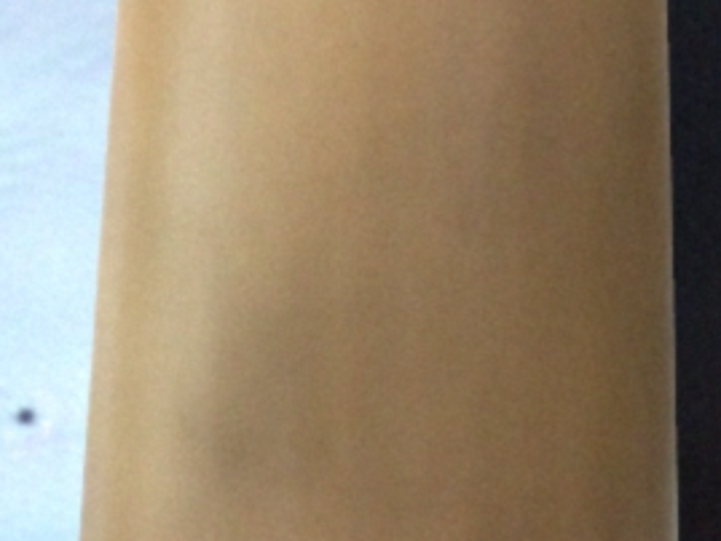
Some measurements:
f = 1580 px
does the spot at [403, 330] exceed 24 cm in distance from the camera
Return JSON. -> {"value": false}
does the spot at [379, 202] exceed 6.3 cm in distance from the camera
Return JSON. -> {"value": true}
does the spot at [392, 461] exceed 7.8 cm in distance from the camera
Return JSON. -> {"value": true}
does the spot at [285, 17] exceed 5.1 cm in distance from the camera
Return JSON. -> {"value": true}
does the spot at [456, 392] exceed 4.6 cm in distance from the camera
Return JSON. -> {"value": true}
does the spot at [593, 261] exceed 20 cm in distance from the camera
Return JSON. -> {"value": false}
